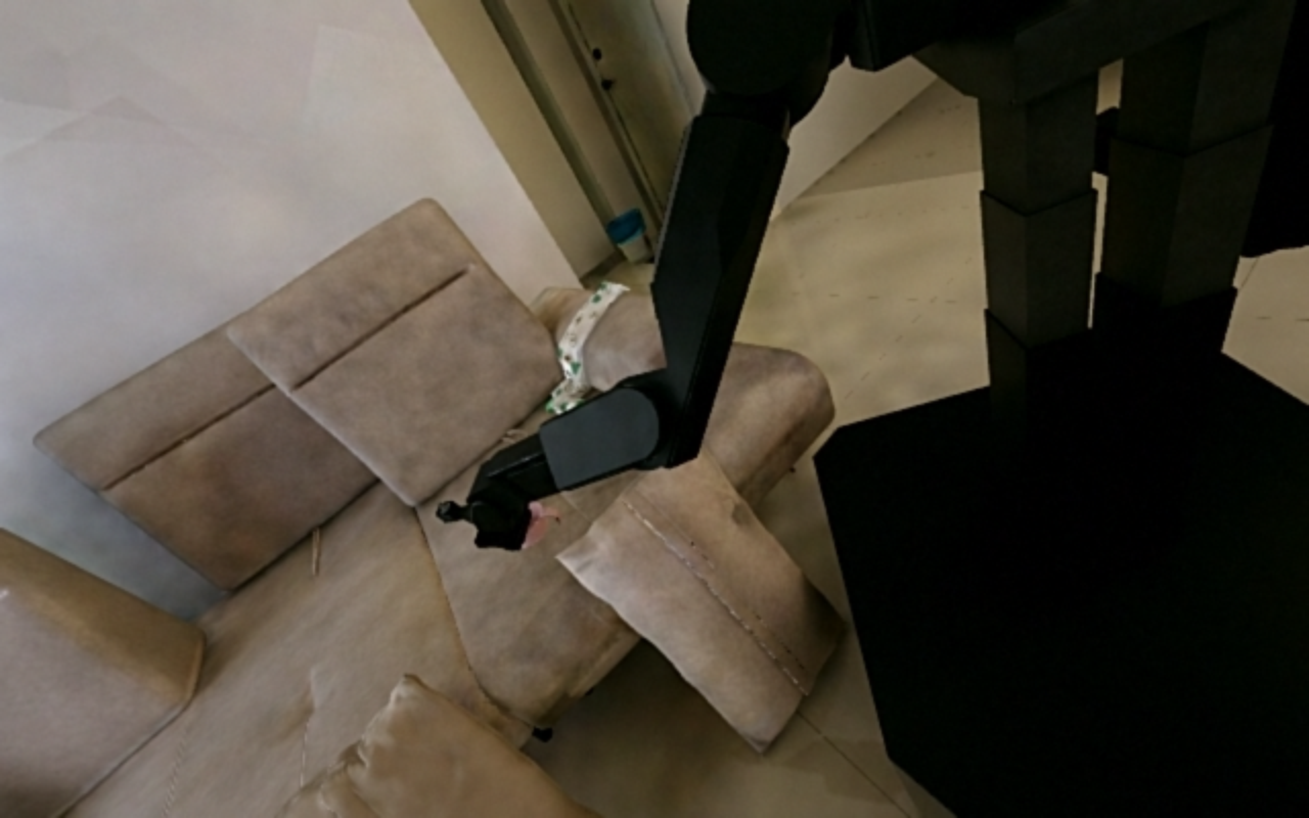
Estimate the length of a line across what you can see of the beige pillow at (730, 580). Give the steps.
Physical size ≈ 25.5 cm
Edges: (662, 652), (772, 537)
Size in the image = √((772 − 662)² + (652 − 537)²) = 159 px
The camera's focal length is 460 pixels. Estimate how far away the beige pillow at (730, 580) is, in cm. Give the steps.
Distance from the camera = focal length × physical size ÷ size in the image = 460 × 25.5 ÷ 159 = 73.8 cm
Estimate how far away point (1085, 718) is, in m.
0.475
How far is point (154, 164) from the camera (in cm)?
121.7
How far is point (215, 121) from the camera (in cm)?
126.0
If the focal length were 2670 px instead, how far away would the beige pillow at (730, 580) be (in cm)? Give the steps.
Distance from the camera = focal length × physical size ÷ size in the image = 2670 × 25.5 ÷ 159 = 428.2 cm
